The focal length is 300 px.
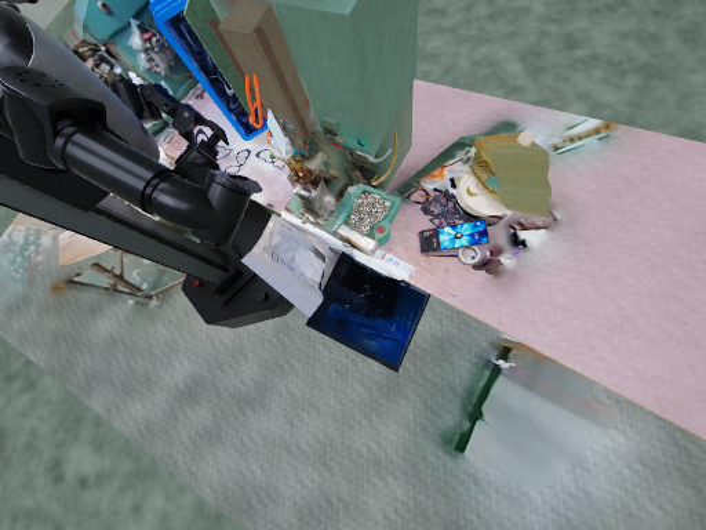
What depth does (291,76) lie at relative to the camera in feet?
1.91

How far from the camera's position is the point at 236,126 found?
1102 millimetres

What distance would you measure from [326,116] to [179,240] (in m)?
0.80

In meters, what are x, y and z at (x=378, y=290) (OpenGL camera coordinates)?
(0.129, -0.129, -1.503)

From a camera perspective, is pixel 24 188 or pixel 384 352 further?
pixel 384 352

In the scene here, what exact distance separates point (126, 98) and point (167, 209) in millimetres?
759

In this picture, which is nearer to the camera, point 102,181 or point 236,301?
point 102,181

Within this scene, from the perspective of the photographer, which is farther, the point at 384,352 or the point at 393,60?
the point at 384,352

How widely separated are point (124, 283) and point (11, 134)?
131.4 cm

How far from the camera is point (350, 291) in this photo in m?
1.53

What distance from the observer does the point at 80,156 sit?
46.1cm

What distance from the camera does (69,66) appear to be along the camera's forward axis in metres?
0.56

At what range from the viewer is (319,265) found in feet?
4.25

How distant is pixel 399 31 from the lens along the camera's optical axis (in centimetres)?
56.9

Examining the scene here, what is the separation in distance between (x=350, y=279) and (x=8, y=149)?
120.7cm

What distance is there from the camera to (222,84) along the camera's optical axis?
0.96 meters

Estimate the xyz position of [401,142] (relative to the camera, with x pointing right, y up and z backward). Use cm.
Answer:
(15.1, 37.6, -91.5)

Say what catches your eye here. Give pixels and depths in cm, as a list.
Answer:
- wooden stool (75,244): 152.3 cm
- mobile phone (480,231): 86.3 cm
